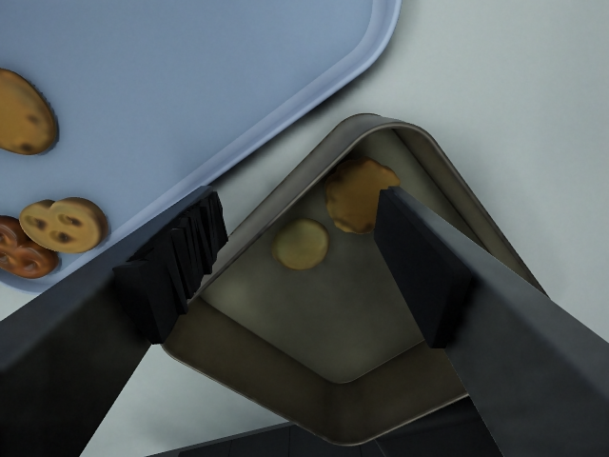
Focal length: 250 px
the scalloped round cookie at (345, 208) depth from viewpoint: 149 millimetres
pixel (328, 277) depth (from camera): 189 millimetres
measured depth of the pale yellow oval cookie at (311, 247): 168 millimetres
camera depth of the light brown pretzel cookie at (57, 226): 157 millimetres
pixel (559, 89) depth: 137 millimetres
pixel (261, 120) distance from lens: 139 millimetres
